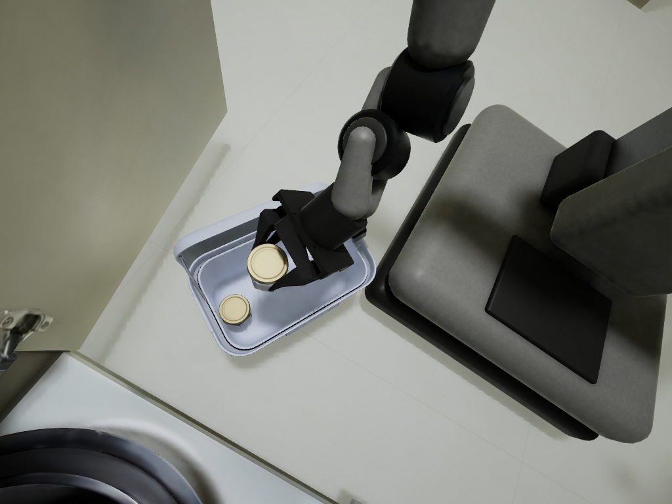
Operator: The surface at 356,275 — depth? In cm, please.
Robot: 52.0
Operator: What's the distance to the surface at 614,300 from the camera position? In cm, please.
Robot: 50.0
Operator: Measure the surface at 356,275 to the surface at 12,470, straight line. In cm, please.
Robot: 44.5
